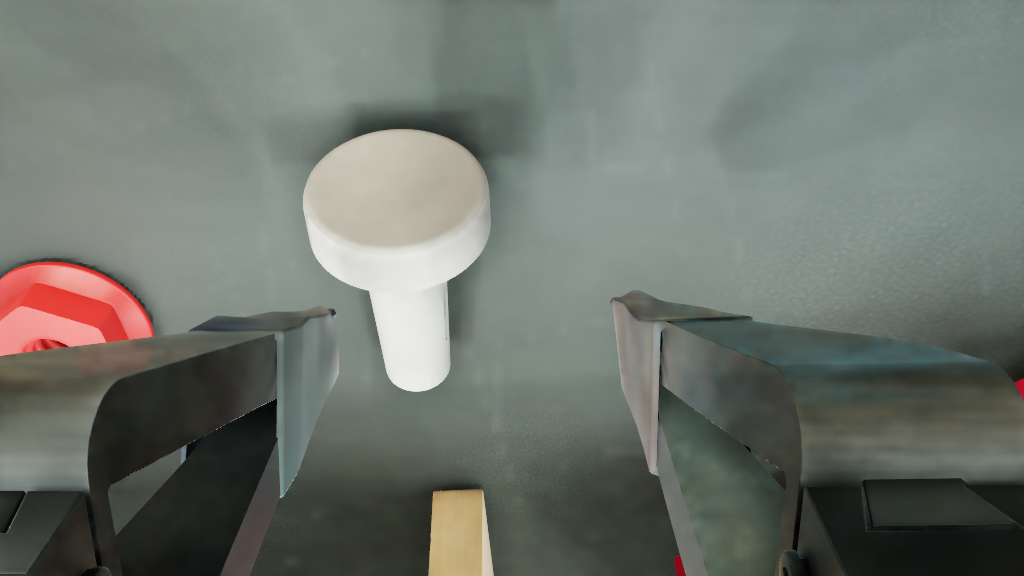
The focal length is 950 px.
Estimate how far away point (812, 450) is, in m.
0.08
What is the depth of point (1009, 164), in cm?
19.0
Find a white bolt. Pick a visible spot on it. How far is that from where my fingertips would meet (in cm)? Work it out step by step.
Where the fingertips would meet: pixel (473, 318), depth ≈ 16.1 cm
White bolt: pixel (419, 187), depth ≈ 17.1 cm
Forward = object depth - fingertip depth = 17.1 - 16.1 = 1.0 cm
Right of the fingertips ≈ -1.0 cm
Down from the fingertips ≈ -2.3 cm
Total distance = √(forward² + right² + down²) = √(1.0² + (-1.0)² + (-2.3)²) = 2.7 cm
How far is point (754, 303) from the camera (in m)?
0.21
